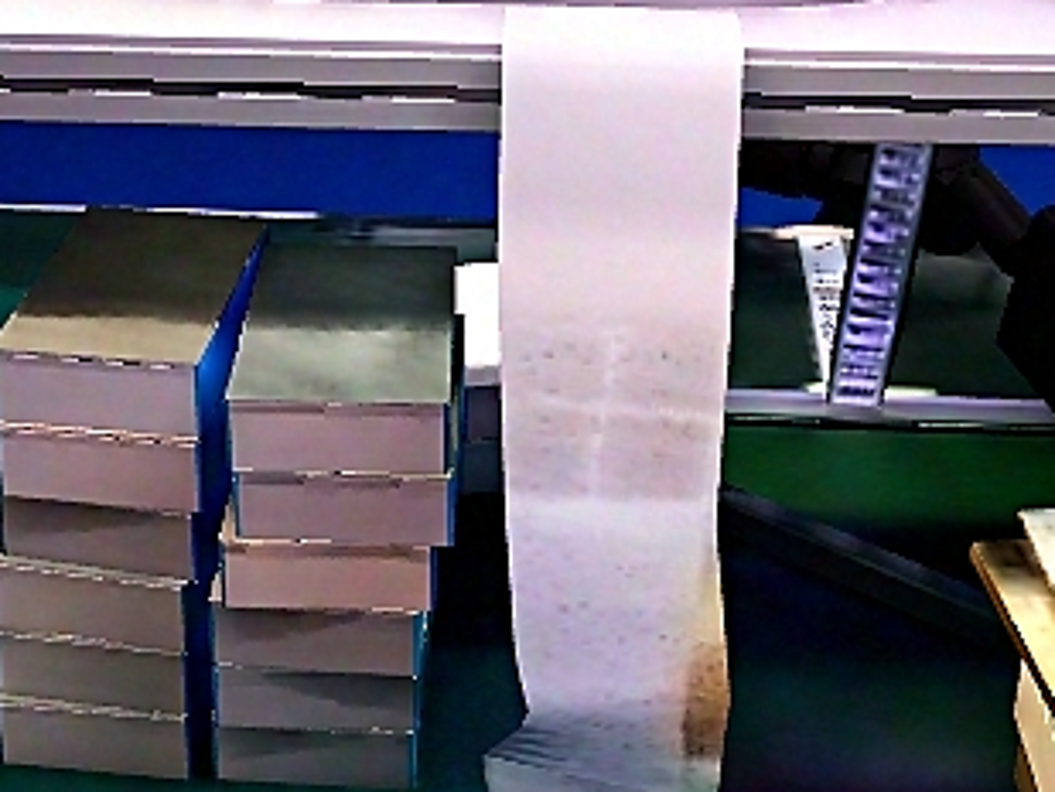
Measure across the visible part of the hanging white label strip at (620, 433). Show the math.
True size ≈ 10.1 cm
Endpoints: (502, 430), (720, 437)
Size in pixels = √((720 − 502)² + (437 − 430)²) = 218 px
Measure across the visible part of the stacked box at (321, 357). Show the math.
True size ≈ 11.1 cm
Endpoints: (235, 356), (453, 361)
Size in pixels = √((453 − 235)² + (361 − 356)²) = 218 px
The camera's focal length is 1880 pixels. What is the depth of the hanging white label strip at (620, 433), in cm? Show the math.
Distance = focal length × true size ÷ size in pixels = 1880 × 10.1 ÷ 218 = 87.1 cm
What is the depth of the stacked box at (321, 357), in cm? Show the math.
Distance = focal length × true size ÷ size in pixels = 1880 × 11.1 ÷ 218 = 95.7 cm
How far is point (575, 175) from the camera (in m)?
0.86
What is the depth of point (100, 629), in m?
1.01
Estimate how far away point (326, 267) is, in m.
1.04
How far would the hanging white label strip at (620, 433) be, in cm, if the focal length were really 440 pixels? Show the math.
Distance = focal length × true size ÷ size in pixels = 440 × 10.1 ÷ 218 = 20.4 cm
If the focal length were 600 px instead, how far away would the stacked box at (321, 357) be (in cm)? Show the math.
Distance = focal length × true size ÷ size in pixels = 600 × 11.1 ÷ 218 = 30.6 cm
